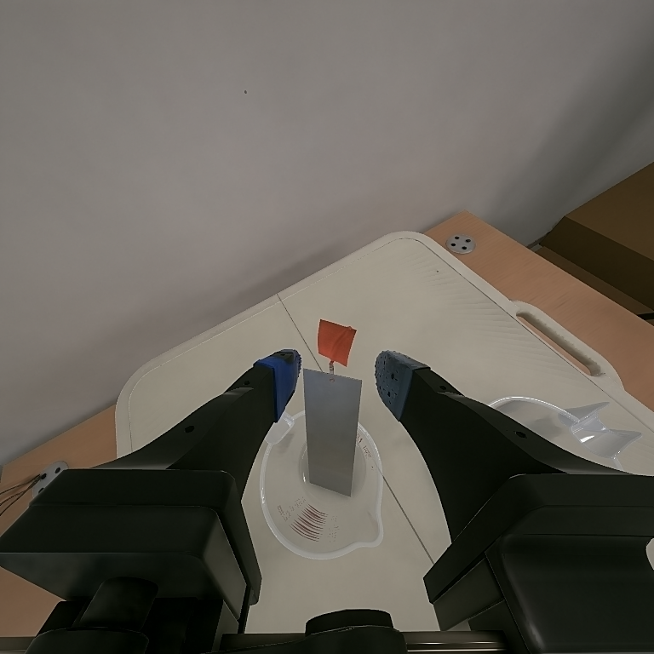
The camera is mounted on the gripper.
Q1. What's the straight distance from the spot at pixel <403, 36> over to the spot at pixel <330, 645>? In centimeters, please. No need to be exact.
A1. Roughly 56 centimeters.

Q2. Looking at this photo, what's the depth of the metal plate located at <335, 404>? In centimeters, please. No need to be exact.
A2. Somewhere near 17 centimeters.

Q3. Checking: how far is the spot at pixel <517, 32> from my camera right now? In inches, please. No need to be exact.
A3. About 16 inches from the camera.

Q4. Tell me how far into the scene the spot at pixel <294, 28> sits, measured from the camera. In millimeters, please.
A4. It's about 267 millimeters away.

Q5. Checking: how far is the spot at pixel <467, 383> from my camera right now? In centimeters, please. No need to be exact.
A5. About 26 centimeters.

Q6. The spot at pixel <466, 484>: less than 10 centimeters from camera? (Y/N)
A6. Y

